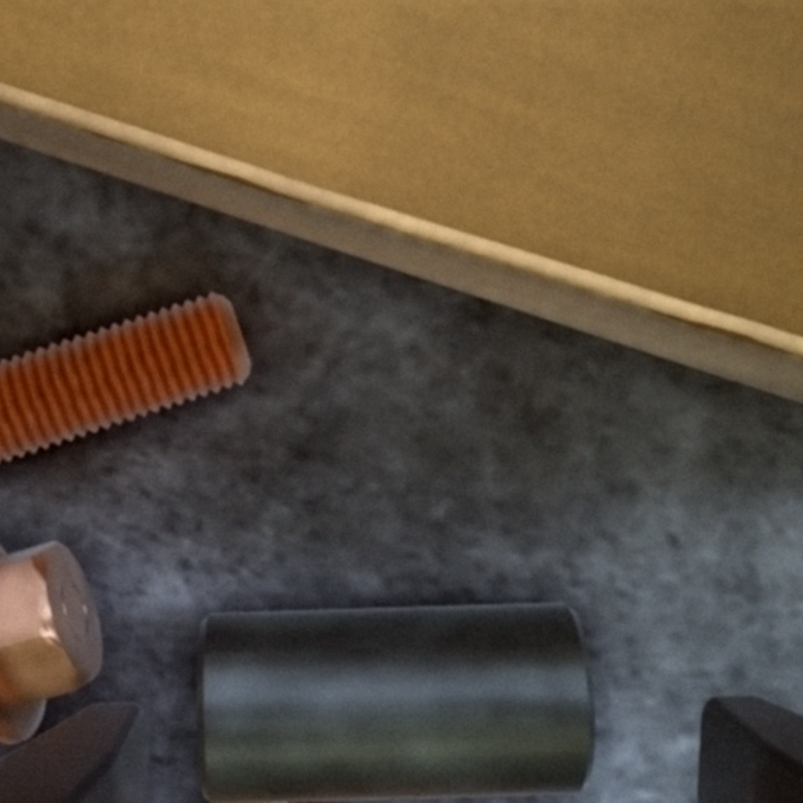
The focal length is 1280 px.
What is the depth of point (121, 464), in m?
0.132
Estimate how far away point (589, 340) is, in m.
0.131
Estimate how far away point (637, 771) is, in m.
0.135
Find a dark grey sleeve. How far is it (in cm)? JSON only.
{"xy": [484, 727], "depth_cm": 11.5}
